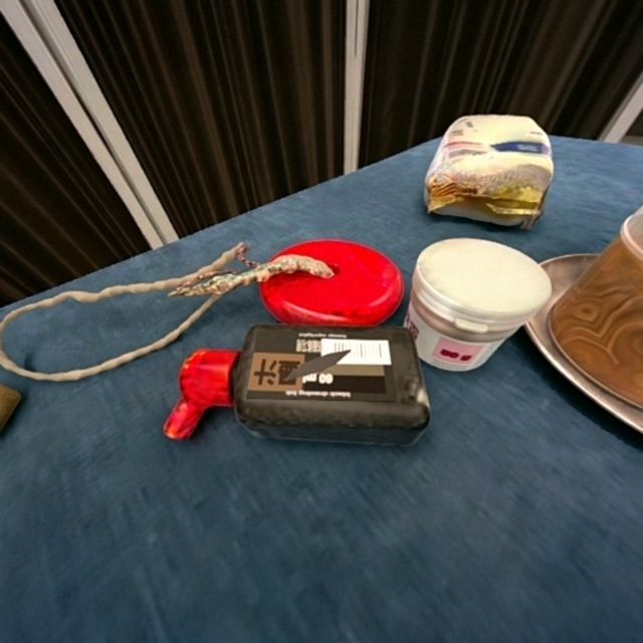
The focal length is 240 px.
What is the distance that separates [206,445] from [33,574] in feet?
0.208

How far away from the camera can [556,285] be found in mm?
161

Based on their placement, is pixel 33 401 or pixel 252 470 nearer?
pixel 252 470

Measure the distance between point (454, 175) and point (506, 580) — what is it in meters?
0.244

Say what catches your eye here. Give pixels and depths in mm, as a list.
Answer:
- beige twisted cord (119, 288): 142 mm
- small black ink bottle (351, 406): 87 mm

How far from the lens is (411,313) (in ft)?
0.415

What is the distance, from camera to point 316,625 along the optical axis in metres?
0.074

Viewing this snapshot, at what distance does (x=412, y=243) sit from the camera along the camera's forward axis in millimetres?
209

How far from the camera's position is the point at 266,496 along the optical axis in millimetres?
96

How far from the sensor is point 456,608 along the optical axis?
0.075 meters

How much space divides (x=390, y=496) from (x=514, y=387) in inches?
3.22

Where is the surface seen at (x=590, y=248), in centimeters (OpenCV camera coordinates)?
(21.2, -5.7, 19.1)

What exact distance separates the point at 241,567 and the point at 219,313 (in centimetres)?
12.8

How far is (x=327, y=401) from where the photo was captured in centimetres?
8.9

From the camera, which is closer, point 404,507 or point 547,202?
point 404,507

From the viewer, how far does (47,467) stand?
107 mm

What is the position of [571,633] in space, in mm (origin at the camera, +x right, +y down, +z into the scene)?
(73, 91, 71)

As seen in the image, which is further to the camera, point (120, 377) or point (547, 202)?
point (547, 202)
